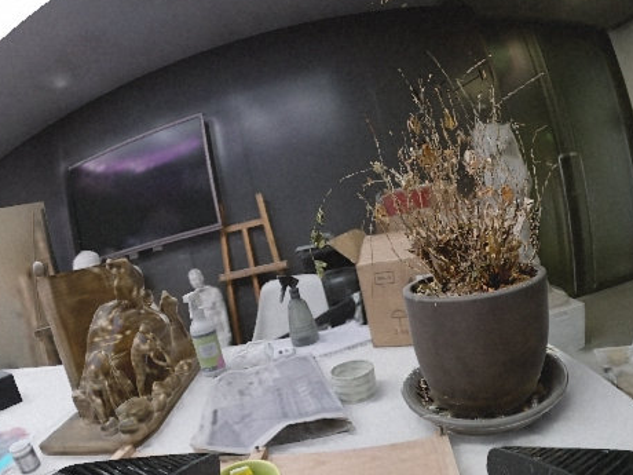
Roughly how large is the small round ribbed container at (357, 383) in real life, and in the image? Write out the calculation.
True size ≈ 7.9 cm
Edges: (333, 386), (375, 377)
Size in the image = √((375 - 333)² + (386 - 377)²) = 43 px
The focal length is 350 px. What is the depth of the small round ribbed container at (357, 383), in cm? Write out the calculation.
Depth = focal length × true size / size in the image = 350 × 7.9 / 43 = 64.3 cm
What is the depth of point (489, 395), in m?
0.440
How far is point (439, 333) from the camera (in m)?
0.452
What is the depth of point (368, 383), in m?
0.616
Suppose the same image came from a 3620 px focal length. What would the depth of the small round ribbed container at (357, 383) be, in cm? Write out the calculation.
Depth = focal length × true size / size in the image = 3620 × 7.9 / 43 = 665.1 cm
